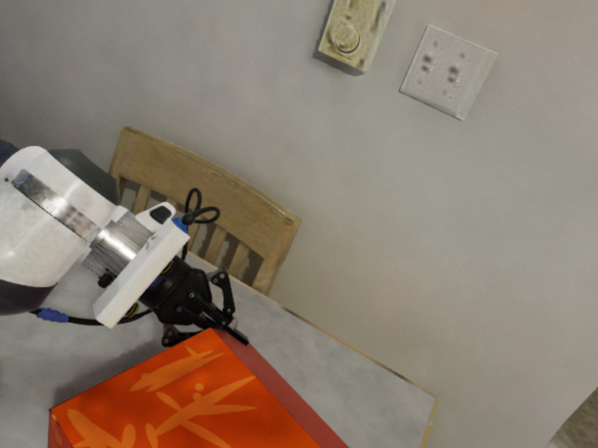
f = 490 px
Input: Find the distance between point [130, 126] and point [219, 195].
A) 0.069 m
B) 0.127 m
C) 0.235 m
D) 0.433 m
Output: C) 0.235 m
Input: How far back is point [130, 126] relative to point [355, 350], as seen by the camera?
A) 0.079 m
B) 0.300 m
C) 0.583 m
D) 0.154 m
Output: D) 0.154 m
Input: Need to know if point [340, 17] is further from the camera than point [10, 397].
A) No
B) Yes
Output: B) Yes
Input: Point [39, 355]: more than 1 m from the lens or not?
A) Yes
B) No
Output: B) No
